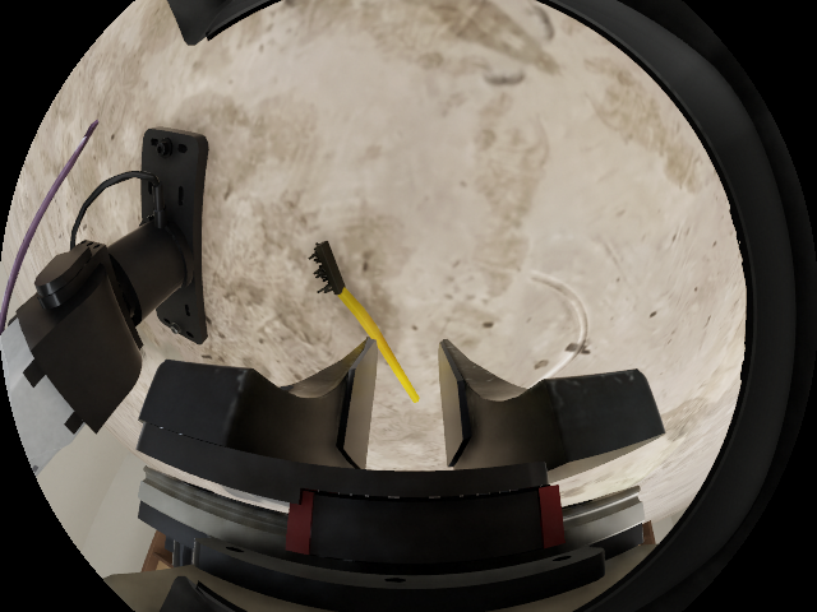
How far forward, along the gripper's axis, is pixel <327, 267> from the tips of the jaws?
Answer: about 4.5cm
How far forward, along the gripper's axis, is pixel <157, 300> from the tips of the jaws?
Answer: about 1.6cm
How far forward, along the gripper's axis, is the yellow handled brush from the tips of the jaws?
Answer: about 4.1cm
How far forward, along the gripper's axis, is pixel <324, 273> from the tips of the jaws?
Answer: about 4.7cm
If the jaws kept going straight ahead, would they pass within 2cm of the yellow handled brush? Reply YES or NO.
Answer: NO
Does reaching pixel <327, 267> mean moving the hand left or right?
Answer: left
